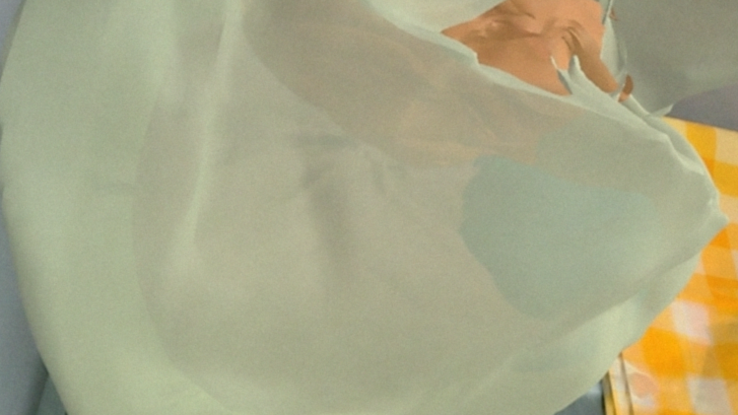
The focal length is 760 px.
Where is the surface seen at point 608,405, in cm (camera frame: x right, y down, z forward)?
(13.0, 10.7, 39.9)

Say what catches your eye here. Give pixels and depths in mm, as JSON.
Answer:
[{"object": "trash bag", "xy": [311, 182], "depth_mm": 247}]

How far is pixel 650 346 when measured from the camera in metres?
0.422

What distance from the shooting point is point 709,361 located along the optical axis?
0.426m

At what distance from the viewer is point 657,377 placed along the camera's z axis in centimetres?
41.1

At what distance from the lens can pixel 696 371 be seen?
1.377ft

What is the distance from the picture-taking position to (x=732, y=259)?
1.590 feet

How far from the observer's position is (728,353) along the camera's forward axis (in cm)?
43.3

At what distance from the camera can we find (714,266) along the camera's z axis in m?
0.477

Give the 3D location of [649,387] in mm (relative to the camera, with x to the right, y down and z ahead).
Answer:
(156, 100, 405)

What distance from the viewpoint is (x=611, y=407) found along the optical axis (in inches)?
15.69
